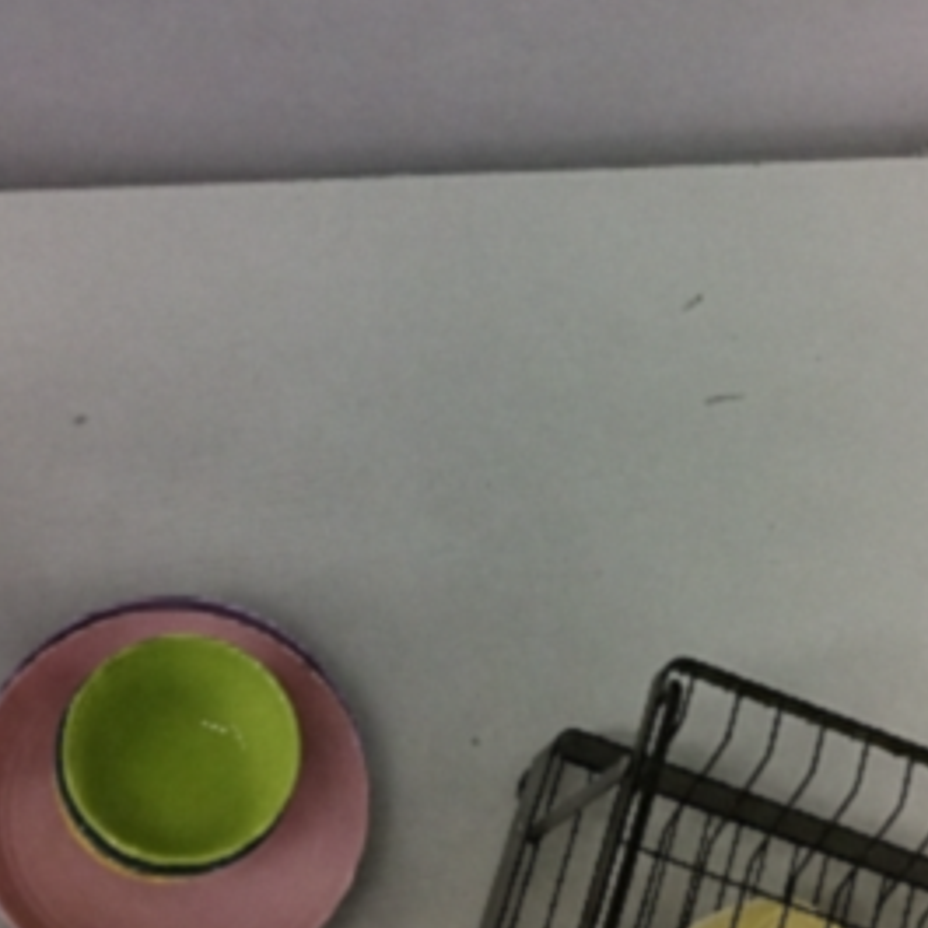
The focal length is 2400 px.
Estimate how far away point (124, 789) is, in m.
1.180
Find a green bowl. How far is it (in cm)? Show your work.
Location: (162, 754)
Edge pixels: (63, 749), (300, 749)
Apparent size = 300 - 63 = 237 px
Physical size ≈ 11.2 cm
Distance from the camera = focal length × physical size / apparent size = 2400 × 11.2 / 237 = 113.4 cm
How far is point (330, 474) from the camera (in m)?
1.340
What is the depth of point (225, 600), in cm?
129.7
